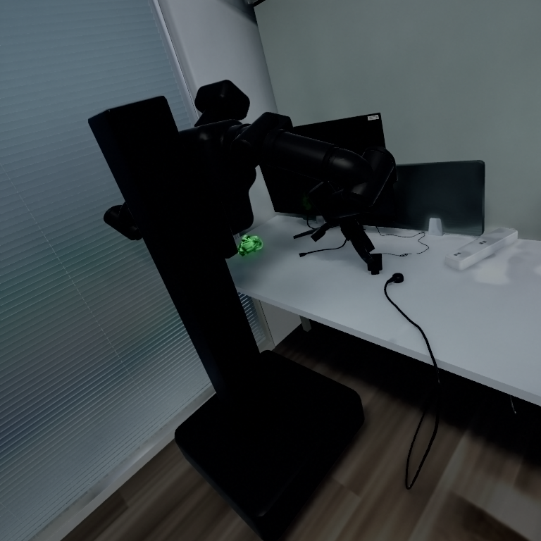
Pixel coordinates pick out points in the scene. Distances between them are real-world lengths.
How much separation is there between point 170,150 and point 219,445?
3.532 ft

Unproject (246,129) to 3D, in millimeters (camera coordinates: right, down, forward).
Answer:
(-59, -349, 865)

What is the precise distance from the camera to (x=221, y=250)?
1055 millimetres

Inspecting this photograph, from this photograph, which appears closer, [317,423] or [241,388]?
[241,388]

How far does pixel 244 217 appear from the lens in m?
1.08

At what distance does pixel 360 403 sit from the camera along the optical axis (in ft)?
4.52

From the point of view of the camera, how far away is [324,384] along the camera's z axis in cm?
146.0

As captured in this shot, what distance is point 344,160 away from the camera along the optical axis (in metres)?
0.74

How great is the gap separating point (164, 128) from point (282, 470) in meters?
1.12

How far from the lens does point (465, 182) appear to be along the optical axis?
1.12m

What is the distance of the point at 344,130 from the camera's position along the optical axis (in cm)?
117.0

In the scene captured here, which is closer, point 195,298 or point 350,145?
point 195,298

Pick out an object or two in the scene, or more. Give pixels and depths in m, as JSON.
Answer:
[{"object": "green cloth", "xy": [247, 241], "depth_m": 1.532}, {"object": "black power cord", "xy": [440, 393], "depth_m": 0.749}, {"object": "white power strip", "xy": [471, 253], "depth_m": 1.049}]

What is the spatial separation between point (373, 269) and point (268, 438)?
0.74m

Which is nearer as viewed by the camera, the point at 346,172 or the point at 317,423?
the point at 346,172

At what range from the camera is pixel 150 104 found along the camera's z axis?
0.84 meters

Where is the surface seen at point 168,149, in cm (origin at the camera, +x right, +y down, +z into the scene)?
(-26.2, -30.9, 89.1)

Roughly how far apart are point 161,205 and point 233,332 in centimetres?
47.3
